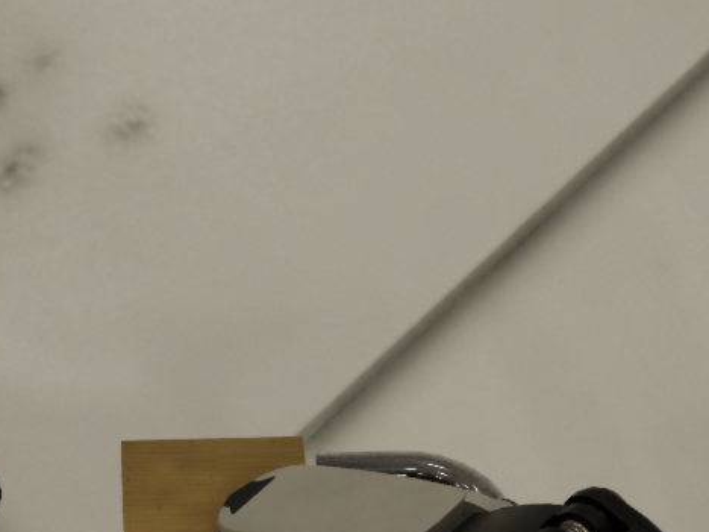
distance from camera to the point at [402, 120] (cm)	110.4
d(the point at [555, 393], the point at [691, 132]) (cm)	6.7
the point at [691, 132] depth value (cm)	111.4
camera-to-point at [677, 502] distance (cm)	107.9
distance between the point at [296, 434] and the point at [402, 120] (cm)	7.4
